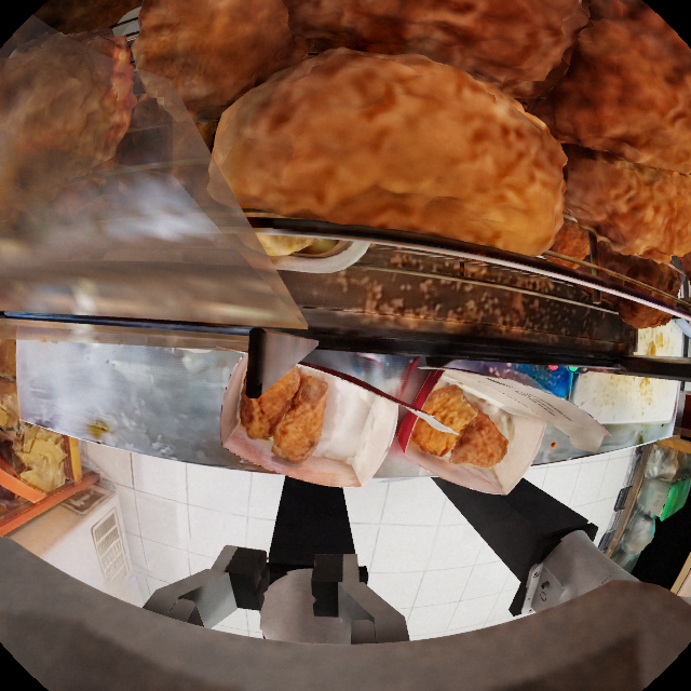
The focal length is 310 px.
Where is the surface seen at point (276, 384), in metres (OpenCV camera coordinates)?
(-0.077, 0.044, 0.346)

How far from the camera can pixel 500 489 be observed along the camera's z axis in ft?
1.22

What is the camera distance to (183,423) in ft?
1.26

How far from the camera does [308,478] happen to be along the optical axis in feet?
1.15

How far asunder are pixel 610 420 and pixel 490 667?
635mm

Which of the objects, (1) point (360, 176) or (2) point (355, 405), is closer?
(1) point (360, 176)

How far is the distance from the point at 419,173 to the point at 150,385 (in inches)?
17.30

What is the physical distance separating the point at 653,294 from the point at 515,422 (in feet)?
0.92

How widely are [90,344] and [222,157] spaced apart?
0.47 m

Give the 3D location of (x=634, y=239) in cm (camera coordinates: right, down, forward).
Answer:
(11.3, -4.2, 8.1)

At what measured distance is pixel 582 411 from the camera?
238 mm

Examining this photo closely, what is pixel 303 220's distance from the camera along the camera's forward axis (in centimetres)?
7.5

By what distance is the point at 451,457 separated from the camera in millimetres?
379

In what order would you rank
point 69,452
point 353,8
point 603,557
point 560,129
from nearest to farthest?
point 353,8, point 560,129, point 603,557, point 69,452

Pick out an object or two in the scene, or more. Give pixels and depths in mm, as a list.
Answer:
- wire rack (631, 294): 85 mm

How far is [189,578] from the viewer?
0.07m

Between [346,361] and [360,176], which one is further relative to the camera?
[346,361]

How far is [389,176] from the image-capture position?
63 millimetres
